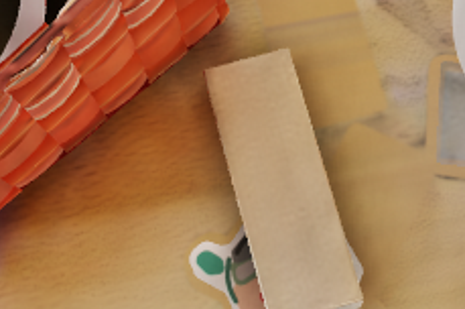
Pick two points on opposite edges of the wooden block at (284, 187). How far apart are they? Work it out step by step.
True span ~ 2.5 cm
Opposite edges: (237, 201), (326, 176)
Span in pixels = sqrt((326 - 237)**2 + (201 - 176)**2) = 92 px
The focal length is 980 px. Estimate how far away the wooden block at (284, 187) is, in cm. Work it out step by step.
Depth = focal length * true span / span in pixels = 980 * 2.5 / 92 = 26.6 cm
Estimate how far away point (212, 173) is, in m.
0.281
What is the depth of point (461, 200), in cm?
27.8
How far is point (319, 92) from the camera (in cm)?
28.9
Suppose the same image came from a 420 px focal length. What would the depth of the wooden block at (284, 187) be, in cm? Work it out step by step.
Depth = focal length * true span / span in pixels = 420 * 2.5 / 92 = 11.4 cm
